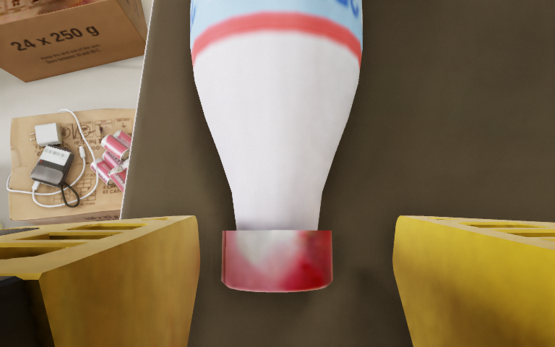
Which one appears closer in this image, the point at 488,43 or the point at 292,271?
the point at 292,271

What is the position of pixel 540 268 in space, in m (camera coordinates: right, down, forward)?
(0.027, 0.010, 0.039)

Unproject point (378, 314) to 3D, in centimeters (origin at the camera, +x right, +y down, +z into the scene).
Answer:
(2.9, 4.0, 10.9)

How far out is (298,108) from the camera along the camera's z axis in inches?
3.23

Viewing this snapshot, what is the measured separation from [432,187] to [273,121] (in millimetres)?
61

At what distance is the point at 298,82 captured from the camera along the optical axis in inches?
3.19

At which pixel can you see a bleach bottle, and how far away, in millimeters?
(263, 90), 81 millimeters

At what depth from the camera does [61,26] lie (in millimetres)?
928

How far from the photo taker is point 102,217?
91.6 cm

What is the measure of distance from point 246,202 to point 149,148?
4.4 cm

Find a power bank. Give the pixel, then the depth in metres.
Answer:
[51, 164], 0.835 metres

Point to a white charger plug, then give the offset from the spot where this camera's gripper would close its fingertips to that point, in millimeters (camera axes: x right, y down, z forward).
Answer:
[53, 133], offset (-510, -105, 760)

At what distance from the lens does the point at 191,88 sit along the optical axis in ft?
0.388

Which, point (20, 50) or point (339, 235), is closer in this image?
point (339, 235)

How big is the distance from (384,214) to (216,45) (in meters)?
0.068

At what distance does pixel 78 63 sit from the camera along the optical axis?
1.099 meters

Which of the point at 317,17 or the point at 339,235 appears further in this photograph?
the point at 339,235

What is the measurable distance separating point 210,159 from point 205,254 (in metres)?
0.028

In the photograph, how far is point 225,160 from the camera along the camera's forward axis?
0.296ft

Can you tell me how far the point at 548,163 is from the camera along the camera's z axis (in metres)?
0.118
